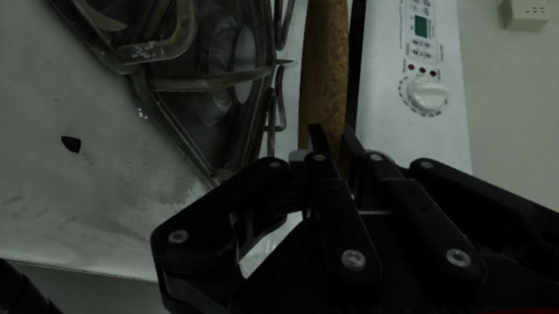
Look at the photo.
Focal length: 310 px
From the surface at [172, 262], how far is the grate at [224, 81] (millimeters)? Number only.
94
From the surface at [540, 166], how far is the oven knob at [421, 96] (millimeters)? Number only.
390
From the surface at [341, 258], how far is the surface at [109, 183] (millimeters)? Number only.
99
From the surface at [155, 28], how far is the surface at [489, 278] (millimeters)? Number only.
156
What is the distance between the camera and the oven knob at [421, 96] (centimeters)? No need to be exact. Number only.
41
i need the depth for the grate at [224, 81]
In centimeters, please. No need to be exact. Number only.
15
